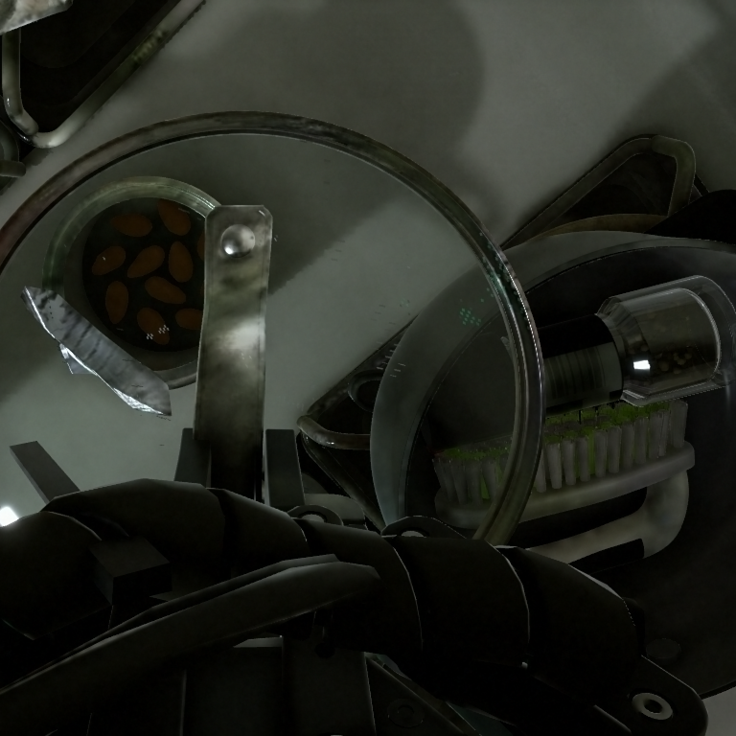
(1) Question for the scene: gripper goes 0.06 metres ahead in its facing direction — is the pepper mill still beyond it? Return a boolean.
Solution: True
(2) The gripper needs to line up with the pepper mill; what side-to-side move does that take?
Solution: Right by 0.152 metres.
